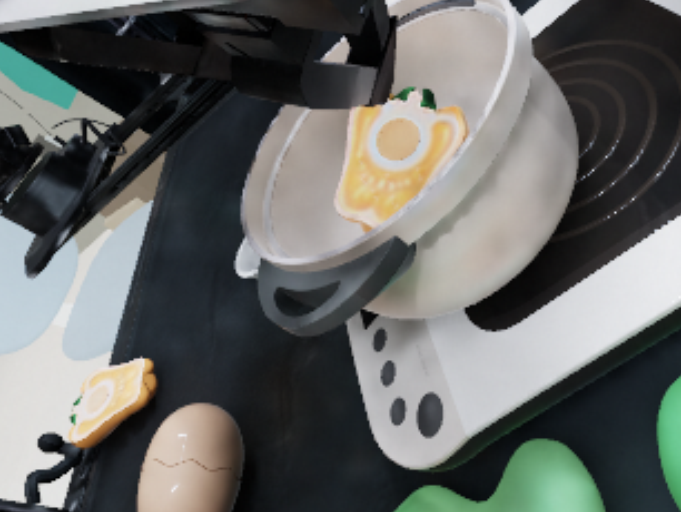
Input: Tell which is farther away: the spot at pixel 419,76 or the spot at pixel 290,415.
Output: spot at pixel 290,415
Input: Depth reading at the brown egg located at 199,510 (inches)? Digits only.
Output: 9.6
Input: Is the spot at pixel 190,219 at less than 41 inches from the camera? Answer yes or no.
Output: yes
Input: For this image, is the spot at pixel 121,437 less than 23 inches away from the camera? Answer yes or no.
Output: yes
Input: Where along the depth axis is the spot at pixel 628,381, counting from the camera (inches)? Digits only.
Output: 6.9
